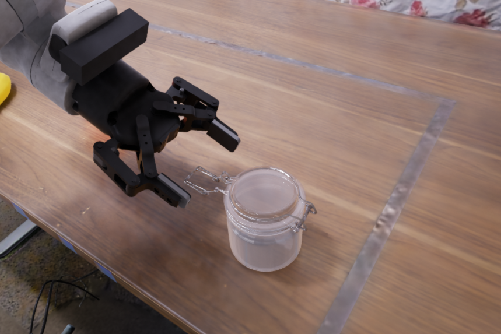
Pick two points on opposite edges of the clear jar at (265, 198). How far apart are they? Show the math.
Physical size ≈ 8.5 cm
Opposite edges: (227, 226), (296, 178)
Size in the image = √((296 − 227)² + (226 − 178)²) = 84 px
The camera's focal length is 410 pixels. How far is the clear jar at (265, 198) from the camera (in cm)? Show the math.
Distance from the camera = focal length × physical size ÷ size in the image = 410 × 8.5 ÷ 84 = 41.5 cm
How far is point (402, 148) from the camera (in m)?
0.55
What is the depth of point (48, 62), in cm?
39.5
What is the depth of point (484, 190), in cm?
48.4
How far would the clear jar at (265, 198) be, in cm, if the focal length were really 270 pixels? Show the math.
Distance from the camera = focal length × physical size ÷ size in the image = 270 × 8.5 ÷ 84 = 27.3 cm
